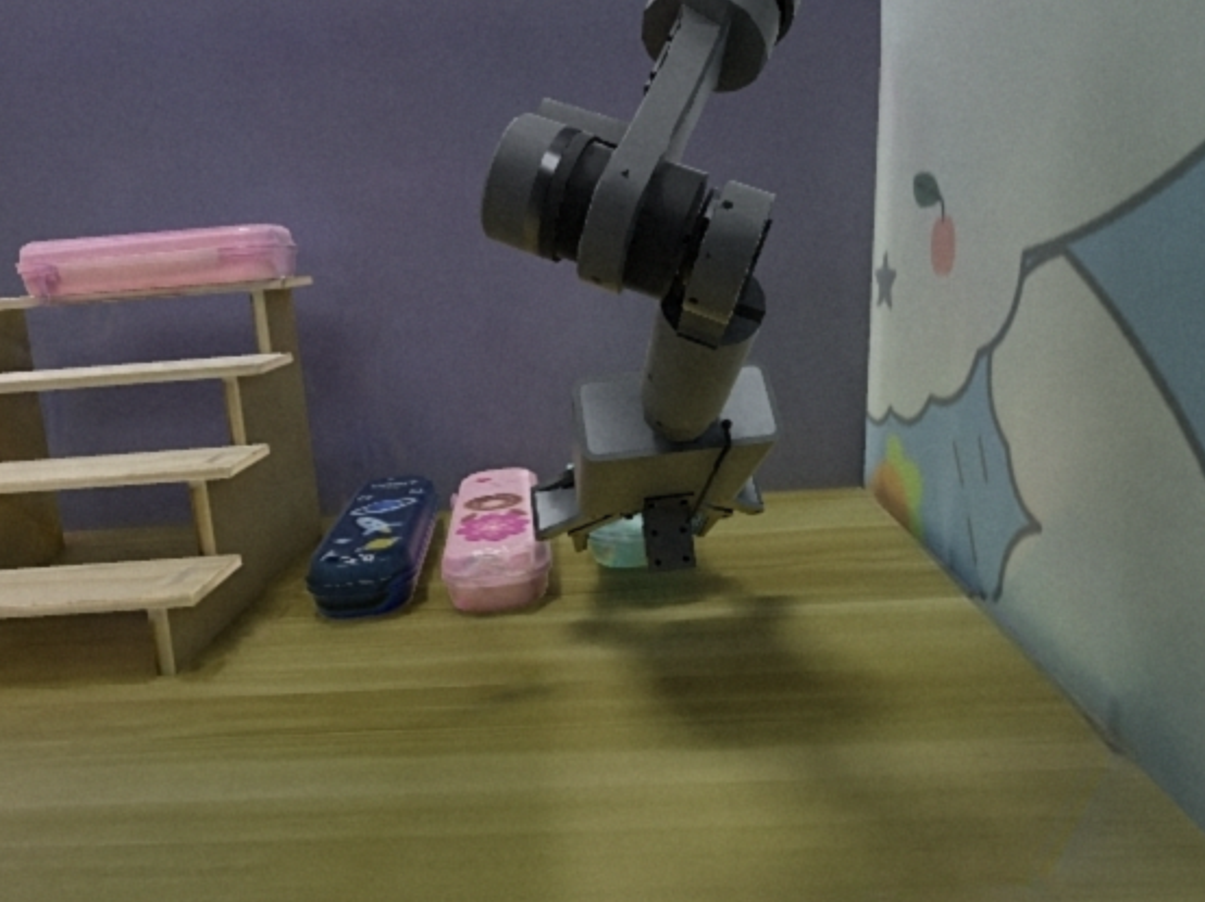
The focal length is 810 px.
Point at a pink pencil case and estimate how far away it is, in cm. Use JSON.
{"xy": [101, 253], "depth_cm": 63.5}
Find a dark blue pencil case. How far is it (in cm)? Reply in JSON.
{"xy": [359, 542], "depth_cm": 57.0}
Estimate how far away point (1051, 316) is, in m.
0.431
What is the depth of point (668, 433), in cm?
37.3
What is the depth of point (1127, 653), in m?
0.372
